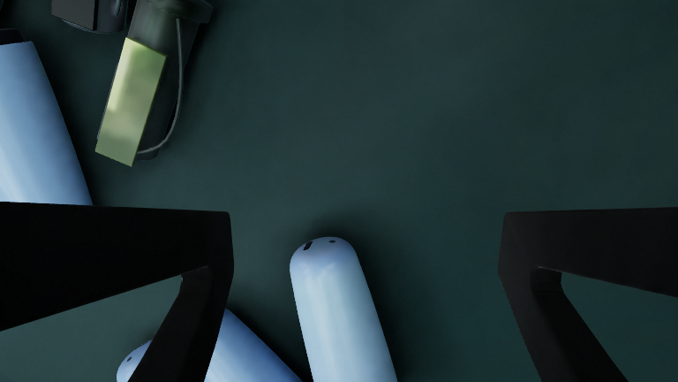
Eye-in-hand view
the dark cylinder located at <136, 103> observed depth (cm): 16.6
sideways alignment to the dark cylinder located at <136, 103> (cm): 8.8 left
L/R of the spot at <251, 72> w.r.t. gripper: left
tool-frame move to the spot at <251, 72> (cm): 4.5 left, 3.3 up, 10.7 forward
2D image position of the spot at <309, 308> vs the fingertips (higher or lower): lower
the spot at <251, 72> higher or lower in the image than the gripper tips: higher
